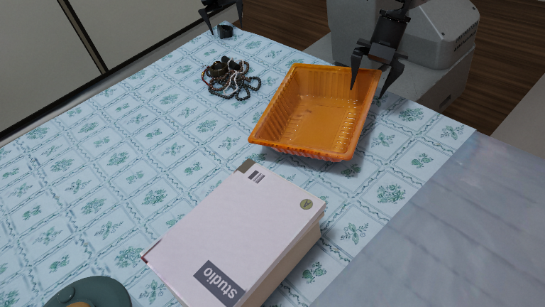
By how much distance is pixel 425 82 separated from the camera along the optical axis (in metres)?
1.190

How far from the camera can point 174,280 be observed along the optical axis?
0.514 m

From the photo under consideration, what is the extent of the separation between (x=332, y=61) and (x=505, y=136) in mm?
654

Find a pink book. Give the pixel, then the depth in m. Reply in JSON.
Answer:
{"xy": [262, 221], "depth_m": 0.555}

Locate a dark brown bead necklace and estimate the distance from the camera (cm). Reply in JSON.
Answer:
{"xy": [245, 86], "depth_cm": 95.5}

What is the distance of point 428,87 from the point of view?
45.98 inches

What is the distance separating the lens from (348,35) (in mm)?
1179

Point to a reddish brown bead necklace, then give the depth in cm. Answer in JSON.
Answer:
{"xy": [215, 89], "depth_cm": 97.4}

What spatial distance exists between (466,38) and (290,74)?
699 millimetres

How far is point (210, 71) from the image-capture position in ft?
3.289

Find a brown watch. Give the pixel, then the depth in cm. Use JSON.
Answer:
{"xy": [216, 71], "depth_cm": 99.4}

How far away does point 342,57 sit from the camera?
126.0 cm

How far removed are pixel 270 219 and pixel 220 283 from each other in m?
0.114

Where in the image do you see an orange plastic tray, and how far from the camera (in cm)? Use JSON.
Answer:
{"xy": [301, 104], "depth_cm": 87.9}

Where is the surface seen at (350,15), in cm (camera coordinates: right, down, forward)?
(23.4, -41.4, 112.5)

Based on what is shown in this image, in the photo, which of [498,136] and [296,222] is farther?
[498,136]

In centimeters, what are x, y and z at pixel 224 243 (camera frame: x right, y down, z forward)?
(-6.9, 13.0, 54.0)

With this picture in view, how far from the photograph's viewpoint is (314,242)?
62.2 centimetres

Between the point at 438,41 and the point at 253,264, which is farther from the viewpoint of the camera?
the point at 438,41

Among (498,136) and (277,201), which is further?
(498,136)

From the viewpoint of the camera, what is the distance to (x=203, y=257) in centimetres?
53.0

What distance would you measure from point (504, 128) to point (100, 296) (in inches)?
53.89
